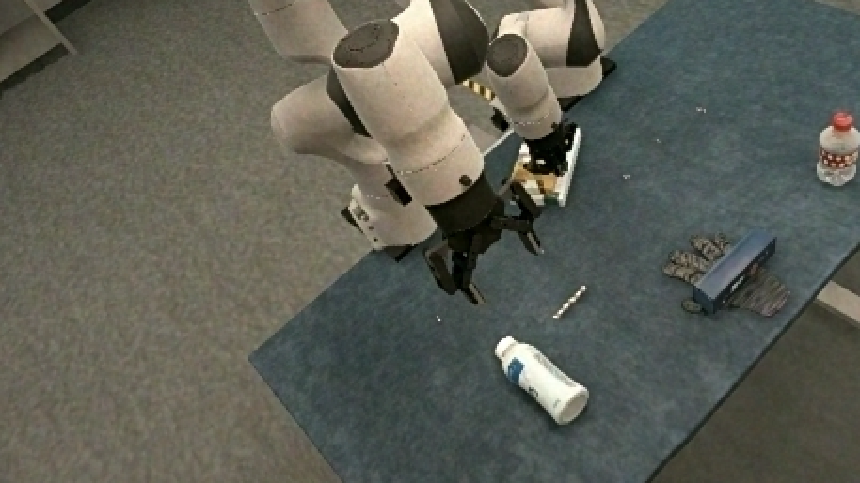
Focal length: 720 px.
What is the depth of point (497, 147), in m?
1.57
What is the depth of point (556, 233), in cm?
138.6
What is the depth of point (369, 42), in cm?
66.3
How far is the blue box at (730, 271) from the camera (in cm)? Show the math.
True size ≈ 17.0 cm
Endpoints: (698, 304), (769, 233)
Size in the image = √((769 − 698)² + (304 − 233)²) = 100 px
Distance from the camera = focal length × true size ÷ size in the image = 720 × 17.0 ÷ 100 = 122.4 cm
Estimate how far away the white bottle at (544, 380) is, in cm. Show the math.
True size ≈ 15.5 cm
Endpoints: (508, 347), (579, 412)
Size in the image = √((579 − 508)² + (412 − 347)²) = 96 px
Distance from the camera = focal length × true size ÷ size in the image = 720 × 15.5 ÷ 96 = 116.2 cm
